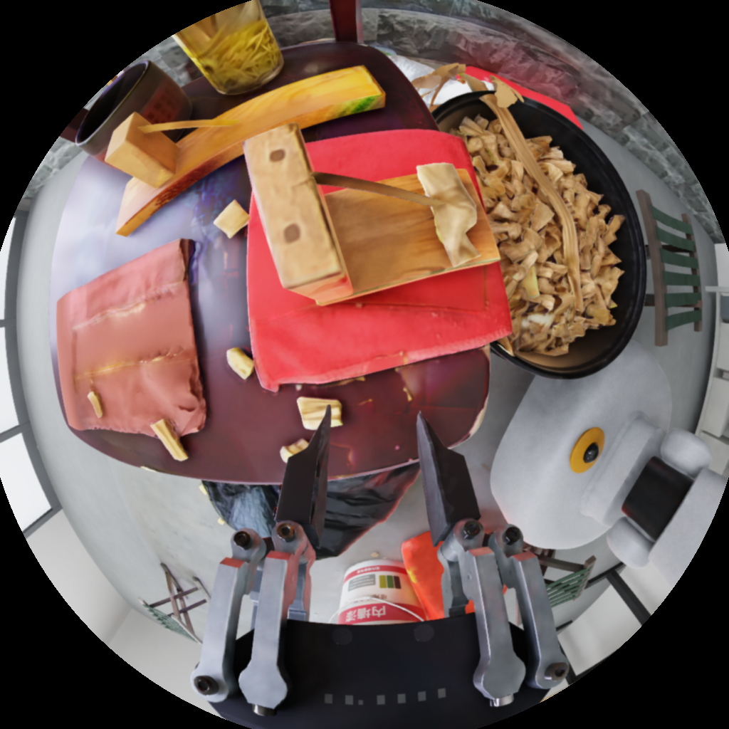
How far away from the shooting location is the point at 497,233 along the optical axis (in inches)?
8.41

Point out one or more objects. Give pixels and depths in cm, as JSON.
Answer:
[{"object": "pink cloth", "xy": [107, 340], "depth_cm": 15.2}, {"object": "crumpled beige strip", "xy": [461, 218], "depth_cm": 10.7}, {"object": "small wooden stand", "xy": [384, 242], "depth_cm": 12.4}, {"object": "long wooden plank", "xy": [320, 102], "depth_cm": 11.1}]

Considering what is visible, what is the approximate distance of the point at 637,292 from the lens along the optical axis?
0.192 m

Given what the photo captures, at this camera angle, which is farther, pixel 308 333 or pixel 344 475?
pixel 344 475

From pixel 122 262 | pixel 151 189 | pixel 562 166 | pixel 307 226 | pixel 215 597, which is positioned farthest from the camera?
pixel 562 166

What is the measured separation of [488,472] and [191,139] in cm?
87.1

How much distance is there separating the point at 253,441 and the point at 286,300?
0.099m

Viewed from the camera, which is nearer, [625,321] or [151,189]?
[151,189]

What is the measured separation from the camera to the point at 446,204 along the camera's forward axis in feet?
0.347

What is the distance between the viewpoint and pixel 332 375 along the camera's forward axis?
150 millimetres

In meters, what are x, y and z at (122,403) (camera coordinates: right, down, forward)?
(-0.215, 0.034, 0.161)

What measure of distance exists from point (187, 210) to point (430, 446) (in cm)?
21.8

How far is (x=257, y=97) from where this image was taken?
110 mm

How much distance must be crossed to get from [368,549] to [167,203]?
940 mm

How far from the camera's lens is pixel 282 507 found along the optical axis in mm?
72

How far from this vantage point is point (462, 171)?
117mm

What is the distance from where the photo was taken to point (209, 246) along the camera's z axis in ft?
0.478

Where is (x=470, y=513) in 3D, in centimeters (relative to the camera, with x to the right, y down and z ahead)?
(3.3, 4.6, 6.8)
